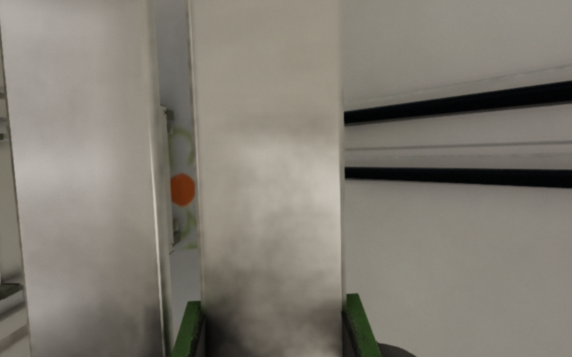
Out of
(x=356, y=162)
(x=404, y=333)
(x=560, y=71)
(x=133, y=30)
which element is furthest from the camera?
(x=356, y=162)

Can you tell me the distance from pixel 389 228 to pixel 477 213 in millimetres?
87

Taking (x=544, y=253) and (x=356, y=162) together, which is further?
(x=356, y=162)

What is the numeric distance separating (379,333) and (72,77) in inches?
14.31

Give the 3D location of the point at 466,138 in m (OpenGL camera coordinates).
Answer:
(0.156, 0.034, -0.329)

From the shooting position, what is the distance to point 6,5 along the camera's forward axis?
0.126 m

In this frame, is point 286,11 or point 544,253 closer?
point 286,11

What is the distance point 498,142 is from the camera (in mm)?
309

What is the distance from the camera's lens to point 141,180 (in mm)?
132

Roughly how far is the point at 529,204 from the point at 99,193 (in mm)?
299

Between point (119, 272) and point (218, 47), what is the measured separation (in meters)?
0.090

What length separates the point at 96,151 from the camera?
0.131 metres

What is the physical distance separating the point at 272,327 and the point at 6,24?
0.145 meters

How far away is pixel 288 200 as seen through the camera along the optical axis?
0.439 feet

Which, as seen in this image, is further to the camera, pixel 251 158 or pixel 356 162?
pixel 356 162

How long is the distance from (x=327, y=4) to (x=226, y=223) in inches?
3.32

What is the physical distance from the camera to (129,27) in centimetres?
12.8

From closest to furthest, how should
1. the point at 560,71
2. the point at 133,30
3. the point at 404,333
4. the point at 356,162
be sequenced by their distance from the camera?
the point at 133,30 < the point at 560,71 < the point at 404,333 < the point at 356,162

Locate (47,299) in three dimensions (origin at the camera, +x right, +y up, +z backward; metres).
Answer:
(-0.090, -0.046, -0.135)

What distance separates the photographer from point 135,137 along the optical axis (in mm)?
131

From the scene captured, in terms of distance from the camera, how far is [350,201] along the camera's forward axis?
1.379ft

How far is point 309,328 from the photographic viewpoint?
13.8 cm

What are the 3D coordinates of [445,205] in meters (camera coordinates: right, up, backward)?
(0.143, -0.024, -0.339)
